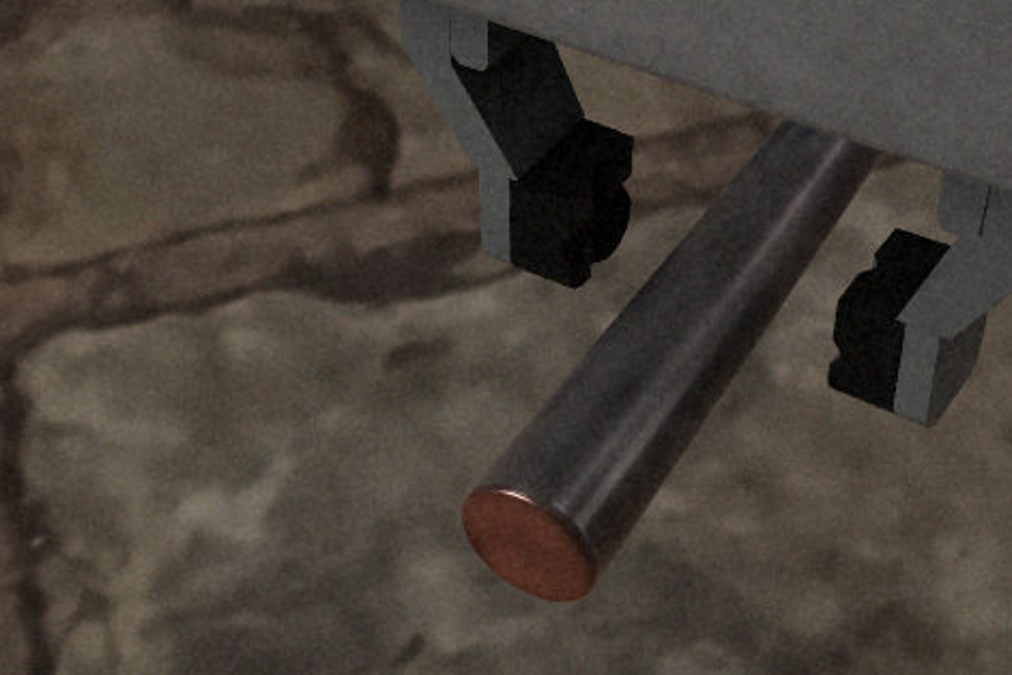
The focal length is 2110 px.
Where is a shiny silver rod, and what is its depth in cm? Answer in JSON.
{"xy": [712, 304], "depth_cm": 27.4}
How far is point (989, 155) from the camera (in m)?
0.231
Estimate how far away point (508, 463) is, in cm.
25.7
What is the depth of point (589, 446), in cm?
25.7
